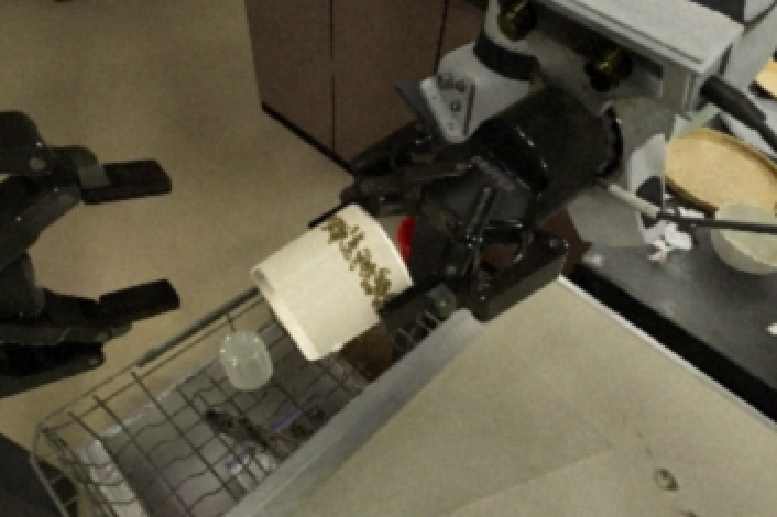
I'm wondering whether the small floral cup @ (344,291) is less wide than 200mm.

Yes

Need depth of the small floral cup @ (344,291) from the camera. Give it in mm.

232mm

